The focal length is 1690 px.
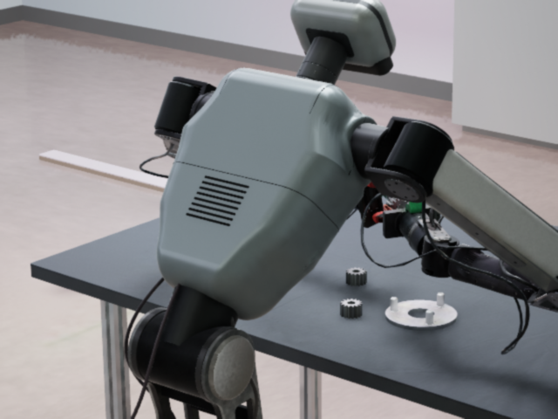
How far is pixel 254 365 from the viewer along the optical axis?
2.73 m

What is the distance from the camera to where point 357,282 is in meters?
3.40

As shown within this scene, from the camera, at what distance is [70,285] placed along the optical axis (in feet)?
11.40

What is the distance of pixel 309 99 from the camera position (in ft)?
8.94

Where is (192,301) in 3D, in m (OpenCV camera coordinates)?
(-0.138, 0.147, 2.699)

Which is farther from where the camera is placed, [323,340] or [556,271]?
[323,340]

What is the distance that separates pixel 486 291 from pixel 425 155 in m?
0.77

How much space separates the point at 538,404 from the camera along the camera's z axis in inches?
112.57

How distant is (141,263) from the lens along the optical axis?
3538 millimetres

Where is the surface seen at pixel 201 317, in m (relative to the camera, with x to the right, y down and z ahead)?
(-0.123, 0.171, 2.693)

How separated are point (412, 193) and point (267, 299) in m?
0.29

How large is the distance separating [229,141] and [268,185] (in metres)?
0.13

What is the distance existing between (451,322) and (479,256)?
0.27 metres

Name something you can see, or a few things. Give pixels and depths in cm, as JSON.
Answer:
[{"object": "silver carrier plate", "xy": [397, 318], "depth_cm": 321.2}, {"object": "metal gear", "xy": [351, 309], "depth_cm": 322.7}]

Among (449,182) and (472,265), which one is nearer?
(449,182)

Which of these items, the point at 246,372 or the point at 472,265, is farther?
the point at 472,265

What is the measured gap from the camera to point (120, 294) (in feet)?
11.08

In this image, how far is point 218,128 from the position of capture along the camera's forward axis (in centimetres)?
279.4
